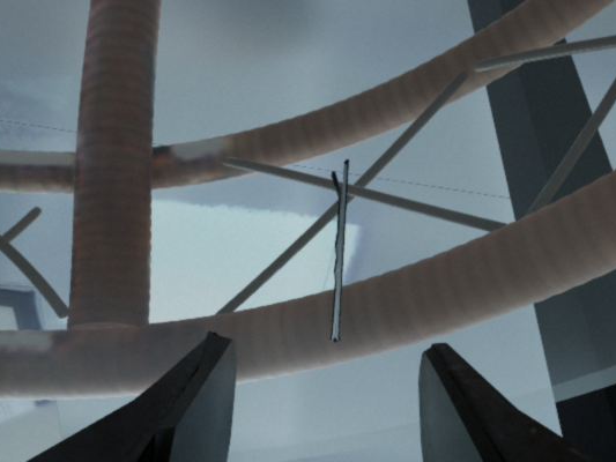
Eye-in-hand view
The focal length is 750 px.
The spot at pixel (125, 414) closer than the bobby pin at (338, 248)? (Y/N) Y.
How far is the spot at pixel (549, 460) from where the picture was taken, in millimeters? 87
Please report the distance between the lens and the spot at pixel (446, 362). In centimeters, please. 12.9
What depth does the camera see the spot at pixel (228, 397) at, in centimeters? 14.1
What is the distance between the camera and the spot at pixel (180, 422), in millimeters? 95
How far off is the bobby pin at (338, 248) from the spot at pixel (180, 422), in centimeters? 6.4
